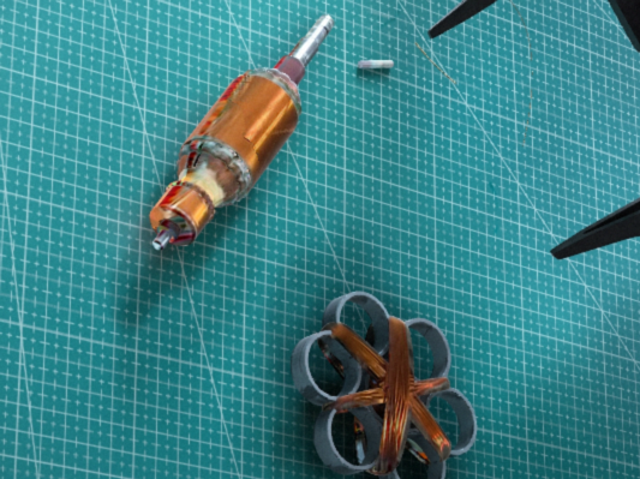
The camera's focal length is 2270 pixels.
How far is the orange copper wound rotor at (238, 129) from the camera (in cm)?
89.1
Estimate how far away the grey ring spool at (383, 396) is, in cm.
91.3
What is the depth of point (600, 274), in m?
1.033
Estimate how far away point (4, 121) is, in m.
0.844
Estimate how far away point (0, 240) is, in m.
0.827
